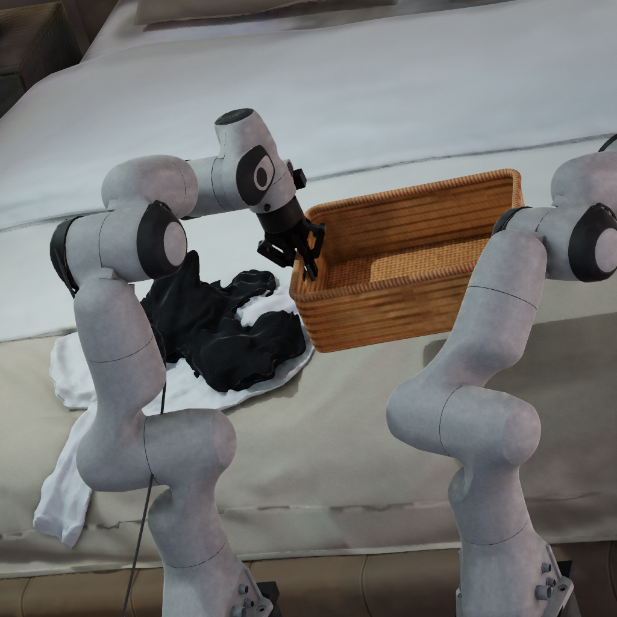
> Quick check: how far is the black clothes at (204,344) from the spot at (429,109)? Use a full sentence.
The vector from the black clothes at (204,344) to the spot at (429,109) has a length of 0.9 meters.
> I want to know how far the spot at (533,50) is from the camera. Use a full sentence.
Looking through the camera, the spot at (533,50) is about 5.1 meters away.
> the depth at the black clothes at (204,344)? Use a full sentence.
As far as I can tell, the black clothes at (204,344) are 4.5 meters from the camera.
